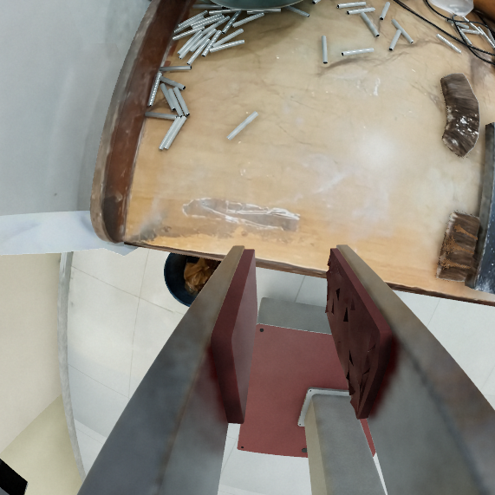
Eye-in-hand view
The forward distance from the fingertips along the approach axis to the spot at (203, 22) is 16.2 cm.
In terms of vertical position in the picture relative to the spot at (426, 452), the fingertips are further up.
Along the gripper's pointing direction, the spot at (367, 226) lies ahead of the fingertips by 13.0 cm.
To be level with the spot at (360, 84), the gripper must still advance 15.1 cm.
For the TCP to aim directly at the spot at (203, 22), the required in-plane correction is 7.2 cm left and 18.3 cm up.
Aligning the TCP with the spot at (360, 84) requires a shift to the right.
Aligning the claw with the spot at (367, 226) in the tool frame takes 6.8 cm right and 1.1 cm down.
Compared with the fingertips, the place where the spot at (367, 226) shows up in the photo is higher.
